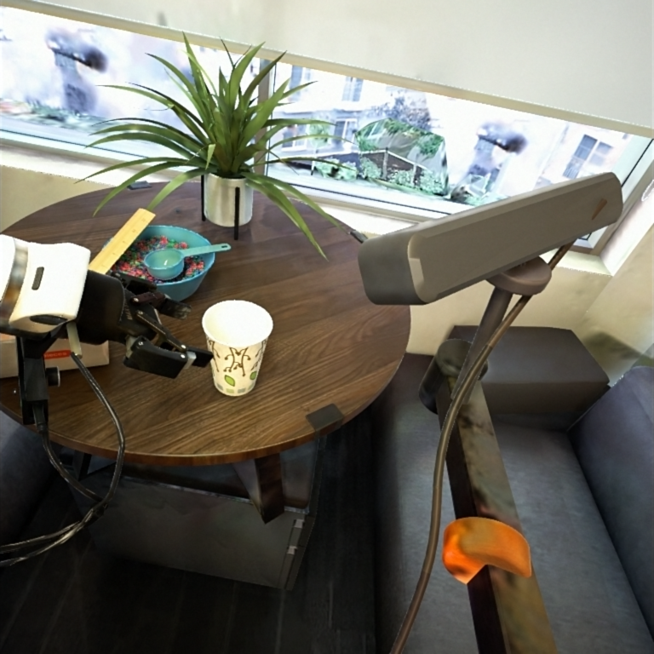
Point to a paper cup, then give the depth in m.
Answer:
(243, 332), 0.625 m

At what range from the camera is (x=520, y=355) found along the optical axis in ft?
4.988

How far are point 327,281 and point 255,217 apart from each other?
26.6cm

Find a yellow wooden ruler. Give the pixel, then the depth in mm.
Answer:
[112, 249], 679 mm

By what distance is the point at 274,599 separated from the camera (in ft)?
4.464

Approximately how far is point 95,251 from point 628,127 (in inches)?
56.08

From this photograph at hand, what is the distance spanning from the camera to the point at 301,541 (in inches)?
42.50

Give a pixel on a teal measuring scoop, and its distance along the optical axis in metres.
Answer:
(158, 265), 0.743 metres

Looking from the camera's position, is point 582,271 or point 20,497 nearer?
point 20,497

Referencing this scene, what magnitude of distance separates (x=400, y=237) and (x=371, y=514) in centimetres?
161.3

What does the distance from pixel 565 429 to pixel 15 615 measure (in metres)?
1.775

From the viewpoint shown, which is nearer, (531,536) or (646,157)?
(531,536)

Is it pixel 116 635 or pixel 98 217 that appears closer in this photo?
pixel 98 217

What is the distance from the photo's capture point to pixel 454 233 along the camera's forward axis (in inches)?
6.92

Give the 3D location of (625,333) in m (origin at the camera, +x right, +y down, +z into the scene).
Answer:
(1.134, 0.024, 1.682)

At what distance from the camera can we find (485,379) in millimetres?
1409

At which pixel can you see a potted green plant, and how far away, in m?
(231, 156), 0.815 m

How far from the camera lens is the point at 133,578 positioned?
1.336 metres

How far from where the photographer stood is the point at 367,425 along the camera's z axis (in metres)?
1.895

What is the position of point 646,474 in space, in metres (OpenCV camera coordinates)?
(0.865, 0.400, 1.198)

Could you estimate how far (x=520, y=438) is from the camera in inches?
58.24
